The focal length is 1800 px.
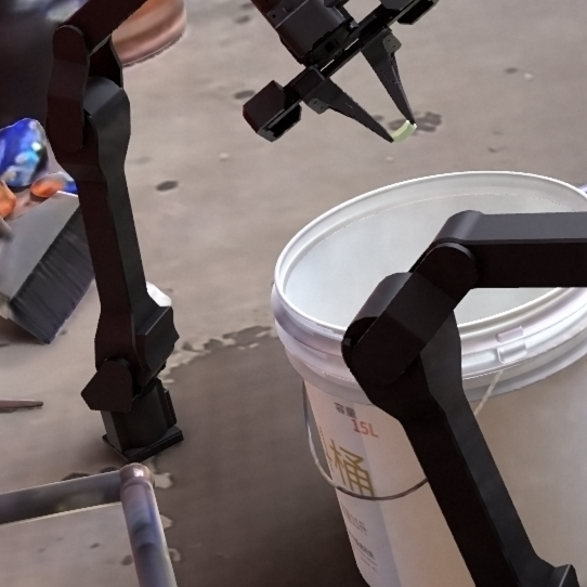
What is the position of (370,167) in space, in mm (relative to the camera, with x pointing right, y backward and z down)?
(101, -2349, -165)

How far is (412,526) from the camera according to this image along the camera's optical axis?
1484mm

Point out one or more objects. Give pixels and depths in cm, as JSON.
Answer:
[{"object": "broom", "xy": [46, 248], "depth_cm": 219.3}, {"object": "blue packet", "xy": [20, 167], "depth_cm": 249.5}]

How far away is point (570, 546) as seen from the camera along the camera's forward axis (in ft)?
4.905

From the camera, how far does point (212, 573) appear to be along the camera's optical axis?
65.01 inches

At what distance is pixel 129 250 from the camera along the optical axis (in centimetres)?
173.9

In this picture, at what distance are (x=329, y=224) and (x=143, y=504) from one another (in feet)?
1.335

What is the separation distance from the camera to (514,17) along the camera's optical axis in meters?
2.714

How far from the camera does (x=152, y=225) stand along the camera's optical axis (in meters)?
2.329

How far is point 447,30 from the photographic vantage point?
2724 mm

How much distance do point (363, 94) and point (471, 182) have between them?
0.990 meters

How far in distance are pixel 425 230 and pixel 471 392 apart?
267mm

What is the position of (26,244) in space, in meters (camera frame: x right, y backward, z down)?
(-0.326, -2.182, -0.060)

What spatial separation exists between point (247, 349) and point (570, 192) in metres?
0.564

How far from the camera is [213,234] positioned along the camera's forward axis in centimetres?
226.9
